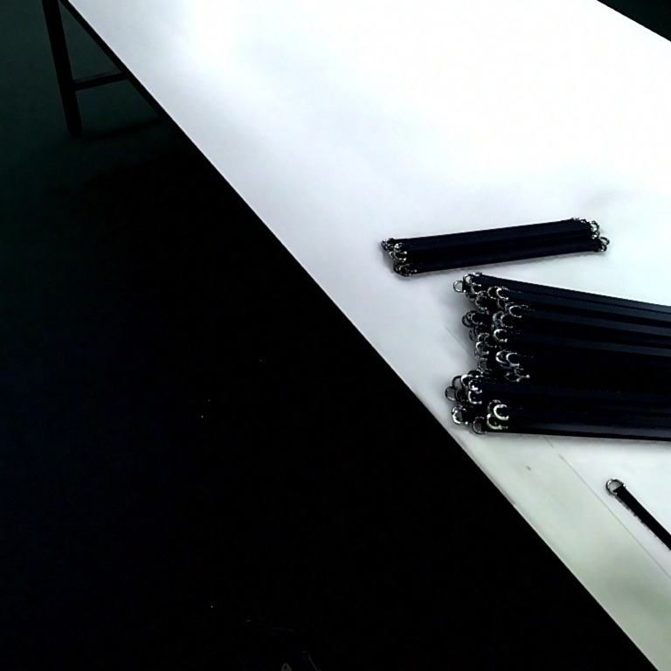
* **d(the point at (x=623, y=220), the black strap near (x=618, y=370)):** 0.41 m
* **distance from camera to the point at (x=623, y=220):** 1.41 m
* **straight-line distance the point at (x=38, y=480) to the point at (x=307, y=150):** 0.98 m
